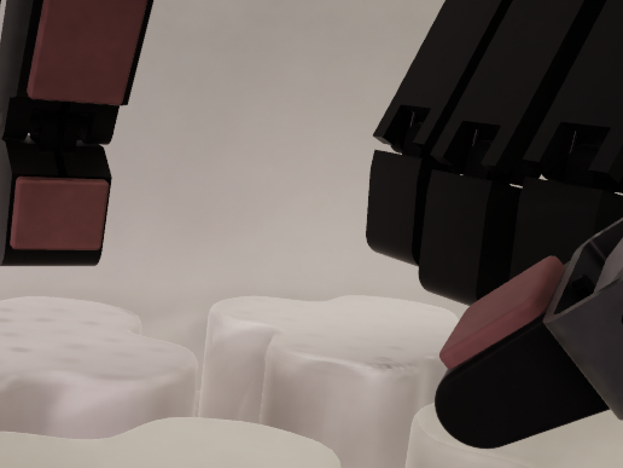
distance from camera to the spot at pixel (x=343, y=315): 0.455 m
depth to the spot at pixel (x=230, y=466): 0.261 m
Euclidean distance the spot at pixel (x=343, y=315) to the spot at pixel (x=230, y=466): 0.198 m
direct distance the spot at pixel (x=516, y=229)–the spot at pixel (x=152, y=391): 0.125 m
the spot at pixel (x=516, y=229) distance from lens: 0.279 m
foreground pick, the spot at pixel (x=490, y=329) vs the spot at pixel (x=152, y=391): the spot at pixel (x=490, y=329)
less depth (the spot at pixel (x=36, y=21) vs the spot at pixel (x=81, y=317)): the spot at pixel (x=36, y=21)
